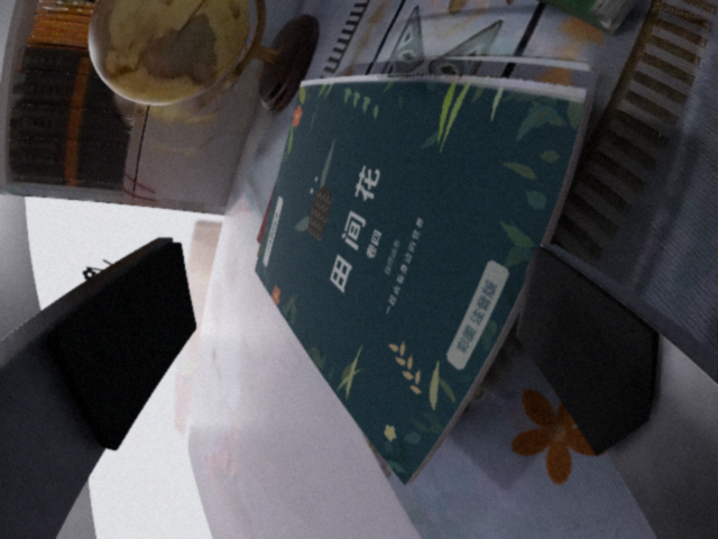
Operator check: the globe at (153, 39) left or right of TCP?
left

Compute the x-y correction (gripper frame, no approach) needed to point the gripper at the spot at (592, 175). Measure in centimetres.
right: 9.8 cm, then up: 2.5 cm

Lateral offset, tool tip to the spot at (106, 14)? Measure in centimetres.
left: 23.9 cm

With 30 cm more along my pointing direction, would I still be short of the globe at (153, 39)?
no

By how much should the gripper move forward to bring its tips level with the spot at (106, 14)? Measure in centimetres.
approx. 20.8 cm

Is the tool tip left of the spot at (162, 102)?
no

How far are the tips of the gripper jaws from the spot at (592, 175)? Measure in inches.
approx. 4.5 in

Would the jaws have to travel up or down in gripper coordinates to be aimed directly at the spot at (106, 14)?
up

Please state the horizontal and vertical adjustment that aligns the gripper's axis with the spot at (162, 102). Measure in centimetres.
left: 21.8 cm, then up: 9.1 cm

